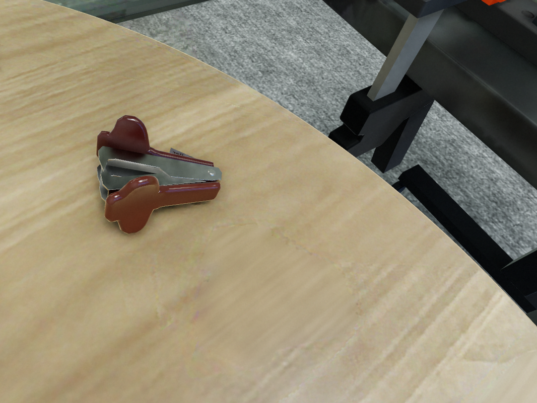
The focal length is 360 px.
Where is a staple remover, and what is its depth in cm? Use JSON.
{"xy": [148, 186], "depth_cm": 13.8}
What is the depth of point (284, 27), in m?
1.488
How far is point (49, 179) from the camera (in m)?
0.174
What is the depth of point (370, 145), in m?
0.271
